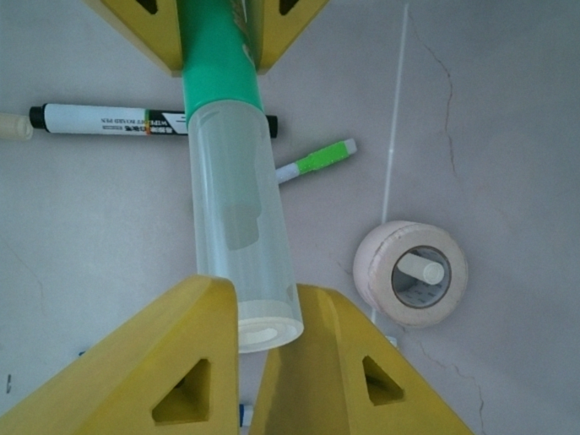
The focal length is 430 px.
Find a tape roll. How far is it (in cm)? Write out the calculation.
Pixel: (407, 307)
Edges: (365, 236), (457, 305)
Span in the image = √((457 - 365)² + (305 - 236)²) = 115 px
True span ≈ 7.7 cm
Depth = focal length · true span / span in the image = 430 · 7.7 / 115 = 28.8 cm
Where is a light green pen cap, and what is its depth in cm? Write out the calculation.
Pixel: (330, 157)
Edges: (298, 168), (355, 144)
Span in the image = √((355 - 298)² + (168 - 144)²) = 62 px
True span ≈ 4.2 cm
Depth = focal length · true span / span in the image = 430 · 4.2 / 62 = 29.1 cm
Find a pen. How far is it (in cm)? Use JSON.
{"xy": [72, 124], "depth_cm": 25.3}
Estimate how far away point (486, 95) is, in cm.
31.5
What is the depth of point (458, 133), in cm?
31.4
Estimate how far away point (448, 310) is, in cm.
28.7
